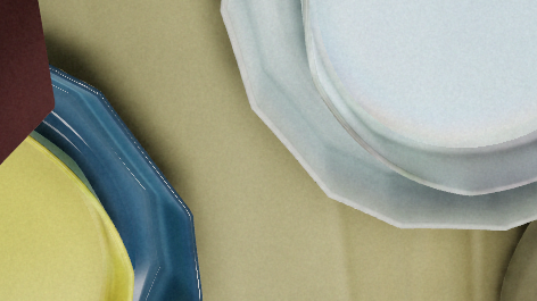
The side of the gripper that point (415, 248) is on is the right.
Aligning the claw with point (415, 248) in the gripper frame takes 3 cm right and 9 cm down.
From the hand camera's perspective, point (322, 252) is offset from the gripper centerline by 8 cm down.
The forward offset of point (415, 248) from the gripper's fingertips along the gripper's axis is 6 cm.
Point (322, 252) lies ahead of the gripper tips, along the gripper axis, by 6 cm.
